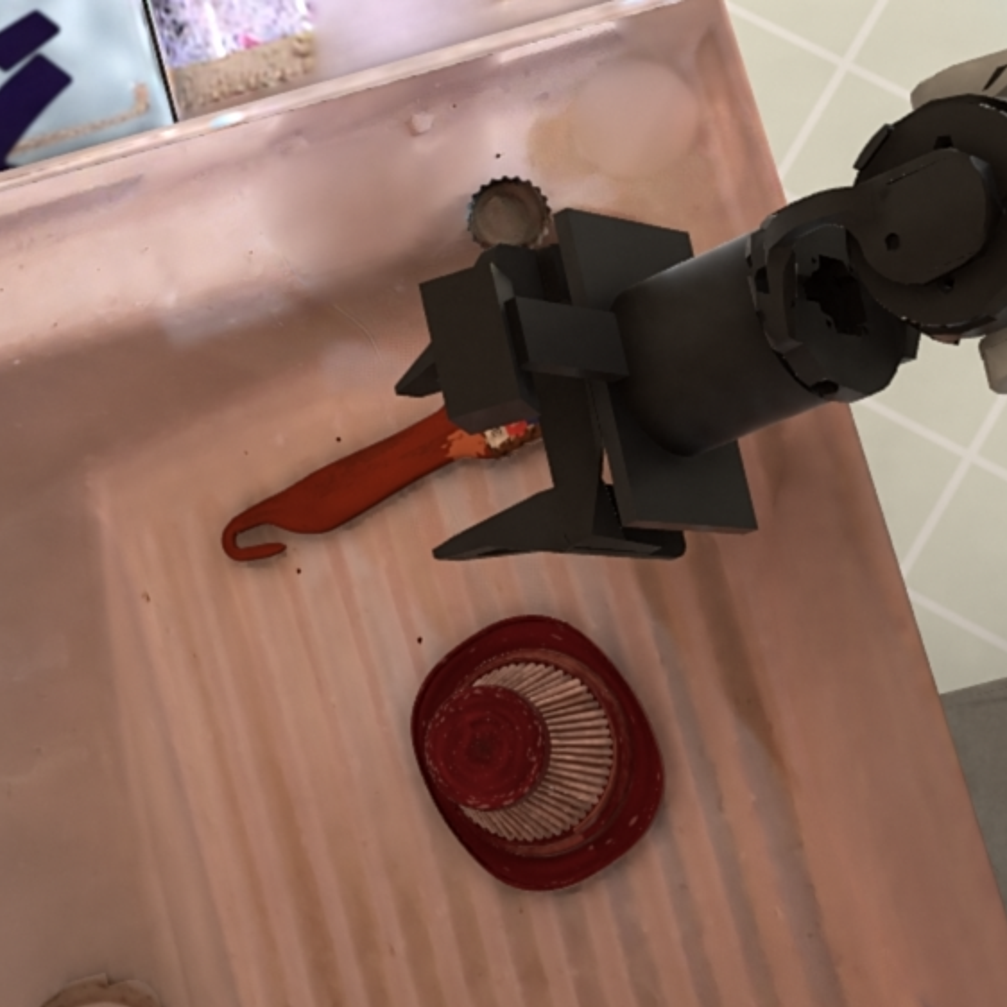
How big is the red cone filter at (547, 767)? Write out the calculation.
Actual size ≈ 10.7 cm
Edge pixels: (463, 641), (612, 865)
Apparent size = √((612 - 463)² + (865 - 641)²) = 269 px
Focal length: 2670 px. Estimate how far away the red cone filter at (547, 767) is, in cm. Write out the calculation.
Distance = focal length × actual size / apparent size = 2670 × 10.7 / 269 = 106.2 cm
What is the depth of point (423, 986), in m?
1.072
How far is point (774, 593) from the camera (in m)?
1.014
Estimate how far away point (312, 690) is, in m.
1.102
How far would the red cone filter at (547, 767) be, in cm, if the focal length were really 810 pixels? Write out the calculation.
Distance = focal length × actual size / apparent size = 810 × 10.7 / 269 = 32.2 cm
